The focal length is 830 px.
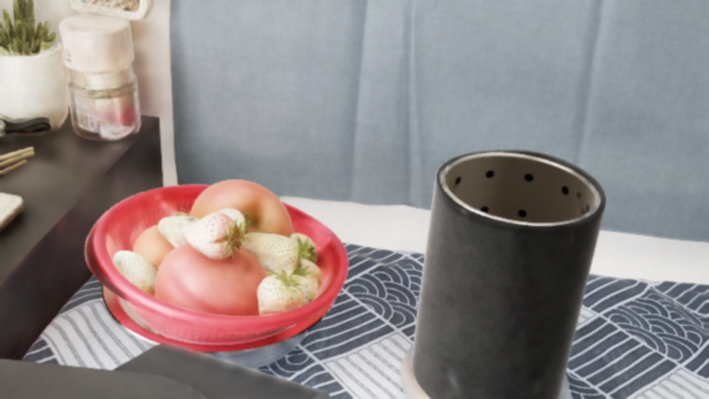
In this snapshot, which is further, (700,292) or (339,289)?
(700,292)

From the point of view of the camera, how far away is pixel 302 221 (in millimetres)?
670

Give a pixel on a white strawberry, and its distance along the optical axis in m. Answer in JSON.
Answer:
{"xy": [268, 248], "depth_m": 0.595}

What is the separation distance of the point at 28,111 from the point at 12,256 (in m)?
0.203

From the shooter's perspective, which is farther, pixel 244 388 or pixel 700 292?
pixel 700 292

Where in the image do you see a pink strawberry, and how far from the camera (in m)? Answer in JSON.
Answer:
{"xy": [209, 239], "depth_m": 0.556}

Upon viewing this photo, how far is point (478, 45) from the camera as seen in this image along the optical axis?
74.2cm

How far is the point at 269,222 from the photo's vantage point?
0.629 metres

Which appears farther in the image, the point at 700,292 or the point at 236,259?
the point at 700,292

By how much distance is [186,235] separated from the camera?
1.877ft

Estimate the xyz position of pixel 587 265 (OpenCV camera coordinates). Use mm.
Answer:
(146, 41, 521)

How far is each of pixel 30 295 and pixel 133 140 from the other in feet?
0.689

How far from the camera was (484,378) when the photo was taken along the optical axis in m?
0.539

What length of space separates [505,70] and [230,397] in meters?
0.559

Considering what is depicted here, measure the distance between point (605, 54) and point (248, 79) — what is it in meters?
0.325

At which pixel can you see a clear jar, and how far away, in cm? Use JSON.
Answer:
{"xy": [114, 82], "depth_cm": 75.2}

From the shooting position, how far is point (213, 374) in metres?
0.260

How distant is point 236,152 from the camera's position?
828 millimetres

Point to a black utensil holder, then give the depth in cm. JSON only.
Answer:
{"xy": [537, 267], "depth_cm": 49.9}

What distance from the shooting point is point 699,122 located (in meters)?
0.740

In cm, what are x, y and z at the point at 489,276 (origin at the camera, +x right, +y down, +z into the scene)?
(8.2, 4.7, 50.7)
